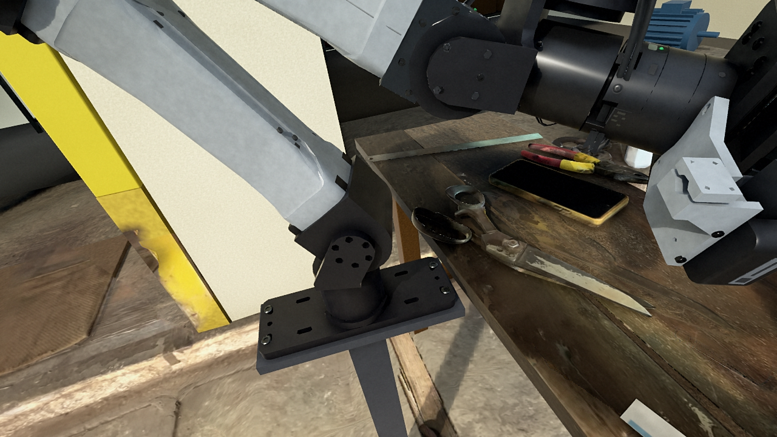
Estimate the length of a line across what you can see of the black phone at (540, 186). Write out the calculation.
Actual size ~ 17.0 cm
Edges: (495, 171), (616, 213)
Size in pixels = sqrt((616 - 495)**2 + (213 - 171)**2) = 128 px
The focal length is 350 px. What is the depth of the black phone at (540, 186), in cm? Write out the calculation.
Depth = focal length * actual size / size in pixels = 350 * 17.0 / 128 = 46.5 cm
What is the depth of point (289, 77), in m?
0.660
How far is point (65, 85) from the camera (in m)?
0.561
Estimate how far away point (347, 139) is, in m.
1.684
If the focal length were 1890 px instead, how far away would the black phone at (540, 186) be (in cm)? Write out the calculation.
Depth = focal length * actual size / size in pixels = 1890 * 17.0 / 128 = 251.0 cm
